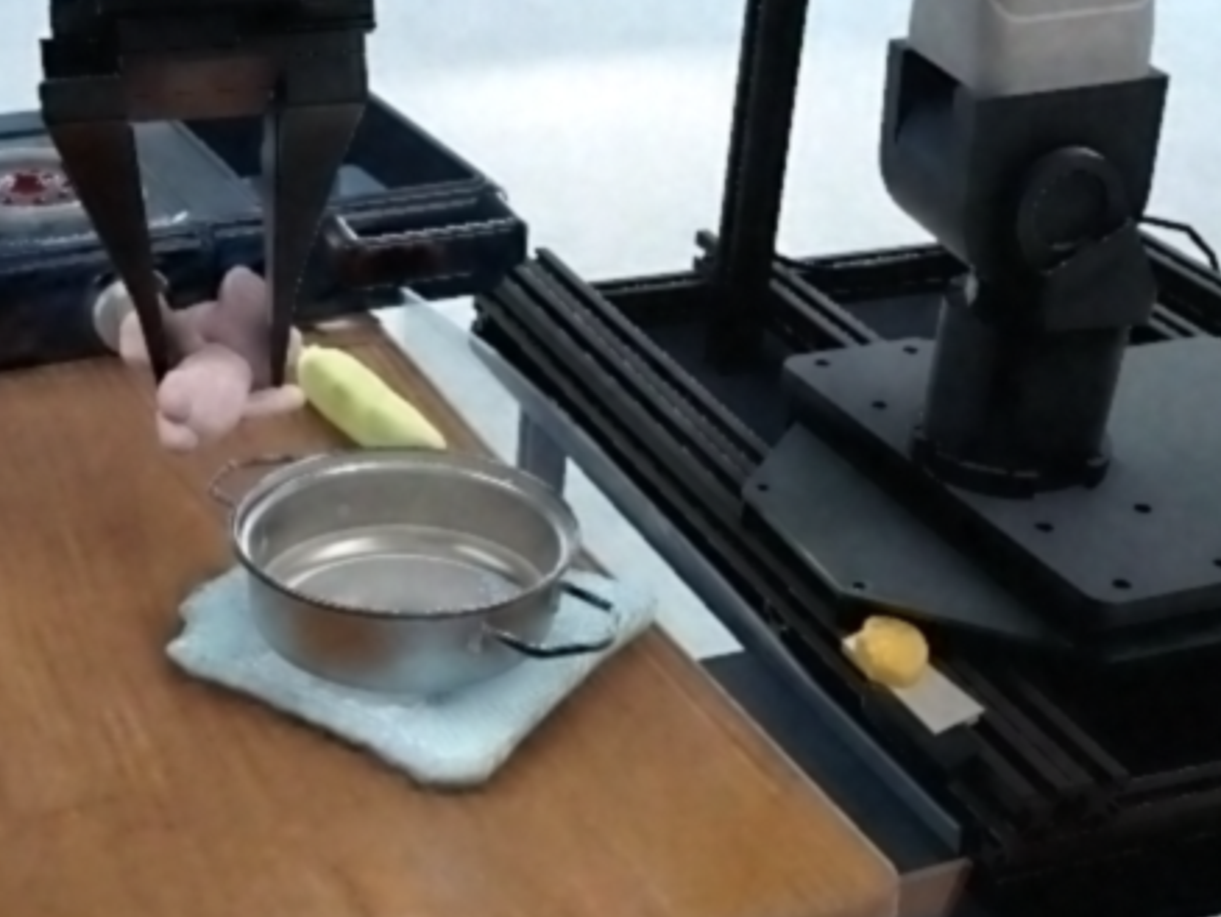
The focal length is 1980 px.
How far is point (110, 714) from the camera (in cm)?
55.6
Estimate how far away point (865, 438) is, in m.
0.72
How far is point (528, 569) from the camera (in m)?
0.60
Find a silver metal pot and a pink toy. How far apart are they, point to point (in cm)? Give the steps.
Silver metal pot: at (344, 578), depth: about 60.2 cm
Pink toy: at (210, 352), depth: about 57.5 cm
Gap in the image plane: about 7.4 cm
Depth gap = 60.2 - 57.5 = 2.7 cm
Distance = sqrt(gap in the image plane^2 + depth gap^2) = sqrt(7.4^2 + 2.7^2) = 7.9 cm
